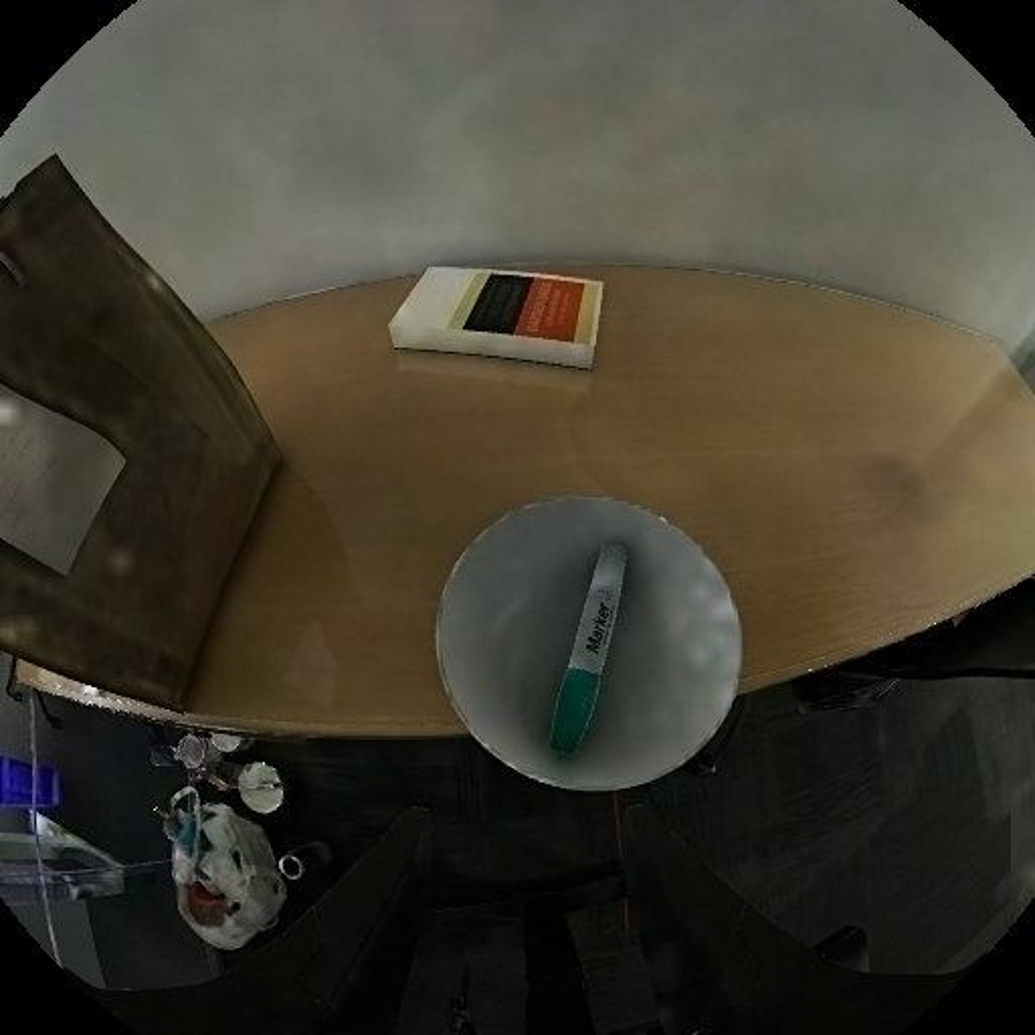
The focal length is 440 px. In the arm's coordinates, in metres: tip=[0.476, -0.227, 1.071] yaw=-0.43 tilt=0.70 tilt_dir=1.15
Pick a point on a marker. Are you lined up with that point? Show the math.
Marker: at (607, 585)
Where the gripper would land if lowered vertically: (521, 751)
Gap right in the image ≈ 0.053 m
Gap up in the image ≈ 0.113 m
Image right, in the arm's axes = (cos(yaw), sin(yaw)) = (cos(-0.43), sin(-0.43)) = (0.909, -0.417)
Image up, in the arm's axes = (-sin(yaw), cos(yaw)) = (0.417, 0.909)
Move = gap right × image right + gap up × image up = 0.053 × (0.909, -0.417) + 0.113 × (0.417, 0.909) = (0.095, 0.081) m
New position = tip + move = (0.476, -0.227) + (0.095, 0.081) = (0.571, -0.146) m
Distance to move = √(0.095² + 0.081²) = 0.125 m
Lined up (within 0.02 m)? 0.125 ≥ 0.02, so no
